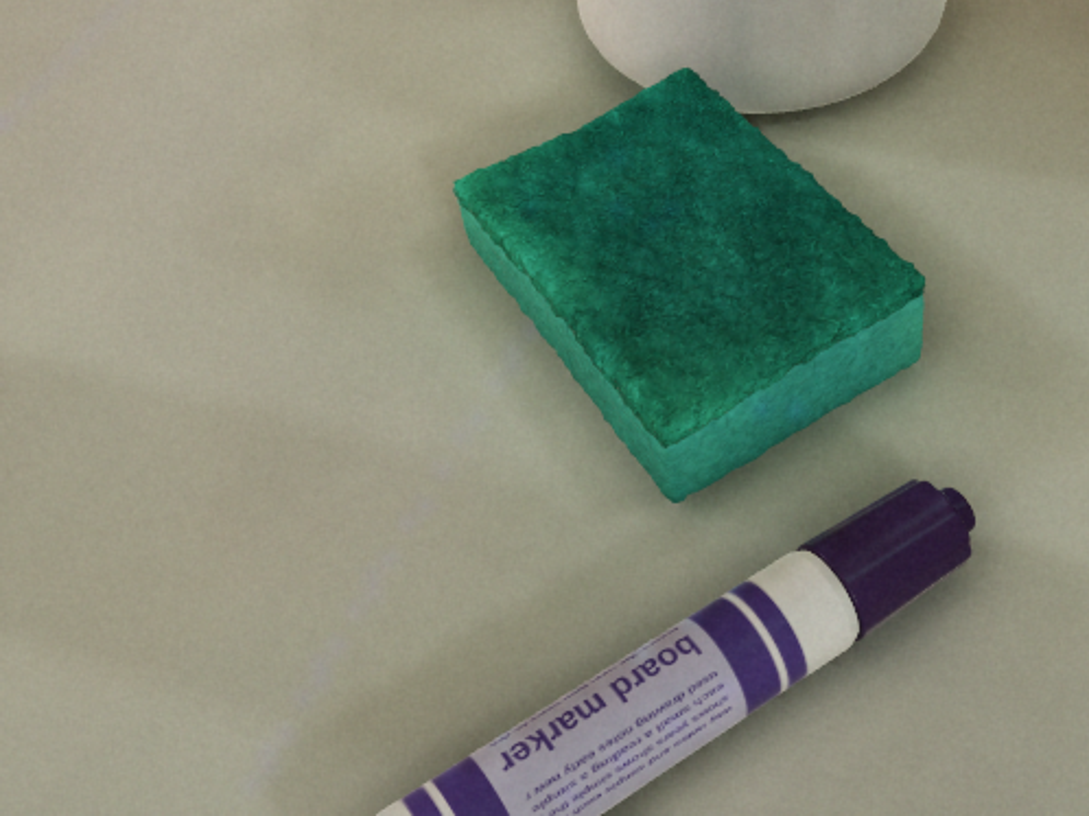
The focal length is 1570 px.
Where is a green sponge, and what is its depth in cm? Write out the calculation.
Location: (700, 298)
Endpoints: (564, 364), (813, 173)
Span in pixels = √((813 − 564)² + (364 − 173)²) = 314 px
Real span ≈ 6.0 cm
Depth = focal length × real span ÷ span in pixels = 1570 × 6.0 ÷ 314 = 30.0 cm
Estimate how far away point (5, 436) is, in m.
0.30
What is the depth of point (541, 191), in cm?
31.0
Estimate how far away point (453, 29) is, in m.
0.38
